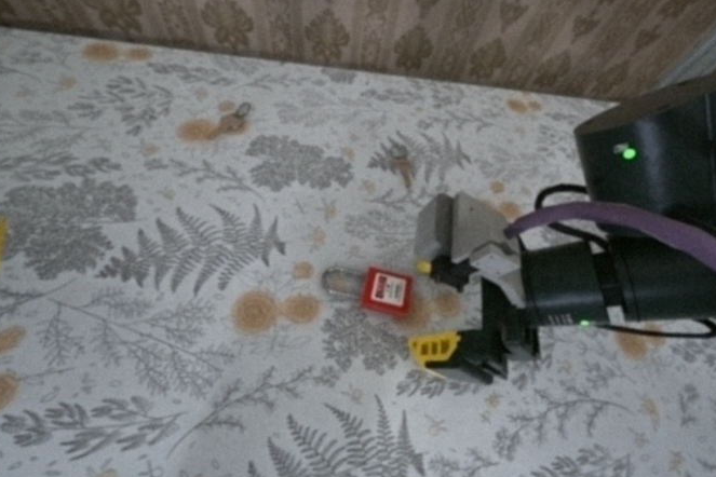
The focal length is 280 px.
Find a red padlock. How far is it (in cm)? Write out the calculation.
Location: (395, 292)
Edges: (322, 277), (410, 298)
Size in the image = sqrt((410 - 322)^2 + (298 - 277)^2) = 90 px
Physical size: about 8.8 cm
Distance = focal length * physical size / size in the image = 280 * 8.8 / 90 = 27.4 cm
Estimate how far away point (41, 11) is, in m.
0.366
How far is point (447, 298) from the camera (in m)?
0.299
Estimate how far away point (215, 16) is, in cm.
39.5
